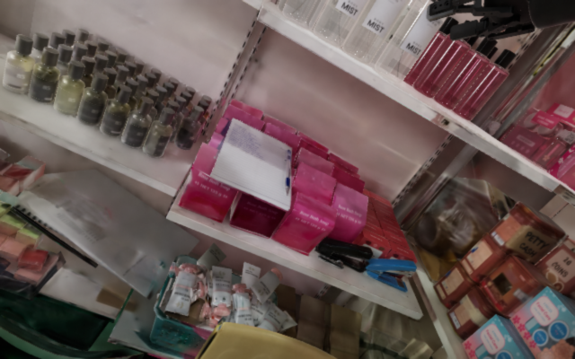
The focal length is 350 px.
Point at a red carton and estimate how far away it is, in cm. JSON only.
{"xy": [381, 246], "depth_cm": 76.0}
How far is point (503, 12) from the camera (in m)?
0.43
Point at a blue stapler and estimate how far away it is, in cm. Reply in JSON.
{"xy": [375, 268], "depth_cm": 75.3}
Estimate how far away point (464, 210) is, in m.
0.95
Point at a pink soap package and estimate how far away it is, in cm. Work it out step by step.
Location: (207, 195)
Opposite edges: (189, 173), (237, 193)
Span in the image = sqrt((237 - 189)^2 + (193 - 173)^2) = 52 px
Actual span ≈ 9.0 cm
Depth = focal length * actual span / span in the image = 350 * 9.0 / 52 = 60.6 cm
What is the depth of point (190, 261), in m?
0.92
